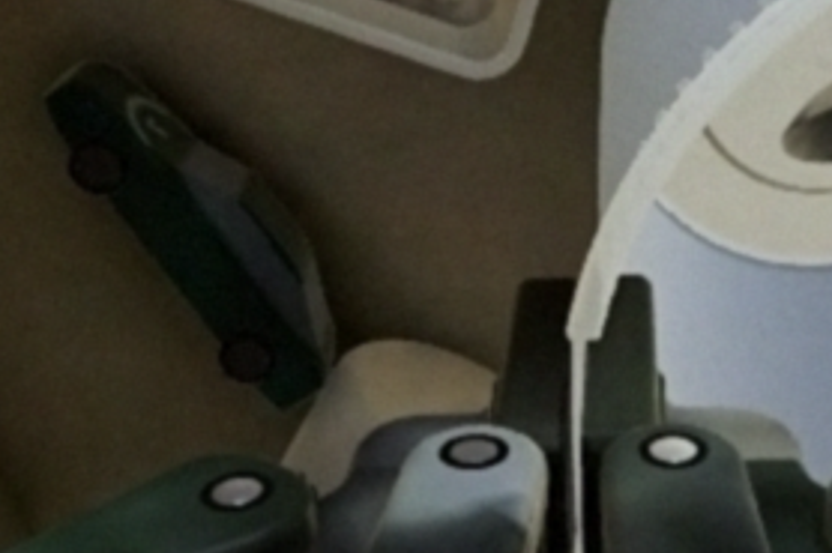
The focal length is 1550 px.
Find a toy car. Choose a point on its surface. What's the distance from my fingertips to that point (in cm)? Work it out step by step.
Where the fingertips would meet: pixel (589, 359), depth ≈ 17.4 cm
Toy car: pixel (115, 115), depth ≈ 26.4 cm
Ahead = object depth - fingertip depth = 26.4 - 17.4 = 9.0 cm
Right of the fingertips ≈ -8.3 cm
Down from the fingertips ≈ -2.7 cm
Total distance = sqrt(ahead^2 + right^2 + down^2) = sqrt(9.0^2 + (-8.3)^2 + (-2.7)^2) = 12.5 cm
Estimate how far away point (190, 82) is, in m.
0.287
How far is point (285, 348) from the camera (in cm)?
27.5
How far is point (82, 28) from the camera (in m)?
0.282
